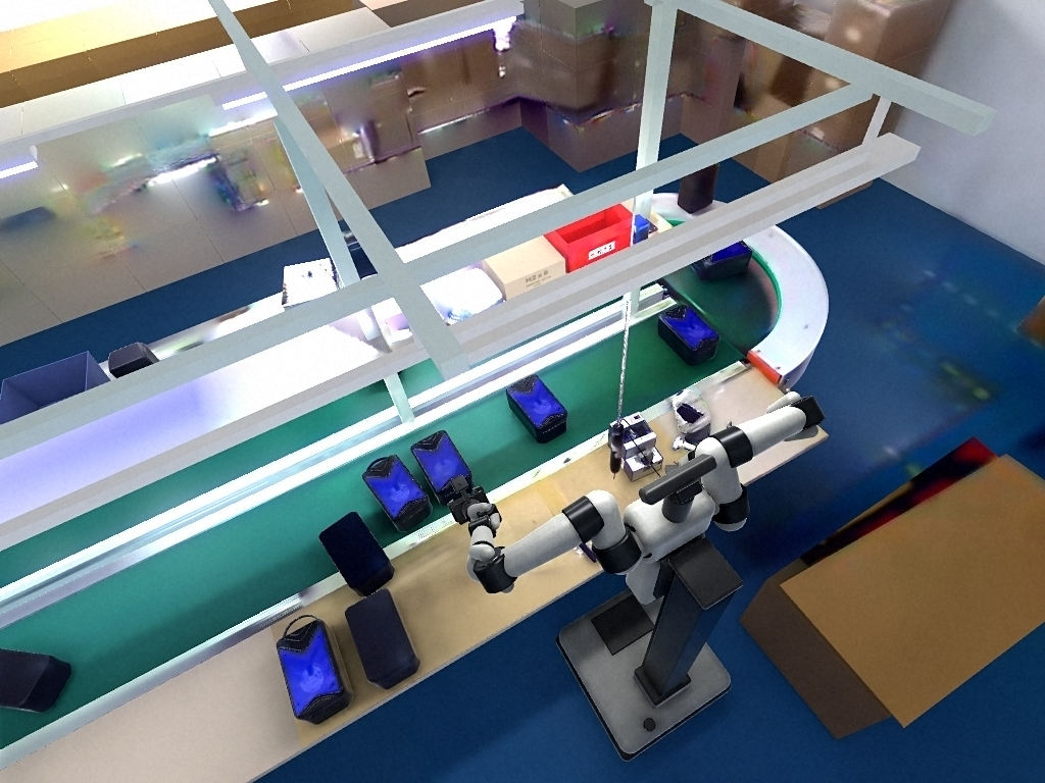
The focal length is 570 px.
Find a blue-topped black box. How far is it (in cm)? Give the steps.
Position in the image: (396, 502)
Endpoints: (379, 504), (415, 479)
Size in the image = √((415 - 379)² + (504 - 479)²) = 44 px
Real size ≈ 13.9 cm
Distance from the camera = focal length · real size / size in the image = 570 · 13.9 / 44 = 180.1 cm
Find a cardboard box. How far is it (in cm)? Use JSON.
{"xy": [971, 581], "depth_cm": 194.9}
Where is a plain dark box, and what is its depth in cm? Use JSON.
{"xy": [29, 693], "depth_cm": 159.8}
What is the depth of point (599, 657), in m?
2.142
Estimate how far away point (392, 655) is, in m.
1.579
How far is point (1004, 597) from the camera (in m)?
1.908
